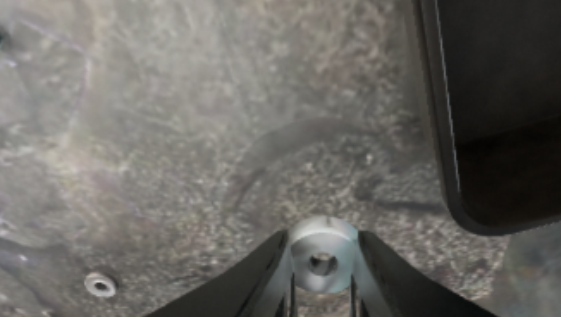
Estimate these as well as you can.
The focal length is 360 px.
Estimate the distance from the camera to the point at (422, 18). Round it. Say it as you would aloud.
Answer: Ten centimetres.
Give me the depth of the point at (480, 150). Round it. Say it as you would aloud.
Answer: Sixteen centimetres.
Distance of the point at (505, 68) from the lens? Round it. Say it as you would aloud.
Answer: Fifteen centimetres.
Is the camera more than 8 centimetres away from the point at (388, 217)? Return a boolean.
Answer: True
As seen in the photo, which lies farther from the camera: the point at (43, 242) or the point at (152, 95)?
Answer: The point at (43, 242).
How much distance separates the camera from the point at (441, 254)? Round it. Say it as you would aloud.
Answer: Twenty centimetres.
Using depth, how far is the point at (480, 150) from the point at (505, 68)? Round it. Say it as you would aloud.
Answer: Four centimetres.
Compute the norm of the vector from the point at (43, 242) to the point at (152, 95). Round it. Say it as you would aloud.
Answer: Eleven centimetres.
